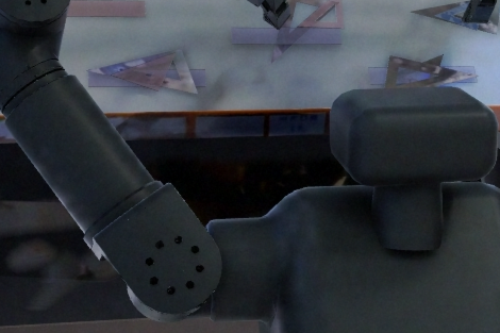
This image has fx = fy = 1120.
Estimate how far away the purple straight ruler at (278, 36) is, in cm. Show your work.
Physical span: about 15.9 cm
Opposite edges: (232, 36), (341, 36)
Apparent span = 341 - 232 = 109 px
Distance = focal length * physical span / apparent span = 1120 * 15.9 / 109 = 163.4 cm
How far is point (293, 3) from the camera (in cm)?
166.2
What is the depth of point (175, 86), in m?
1.549
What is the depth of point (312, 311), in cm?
102.4
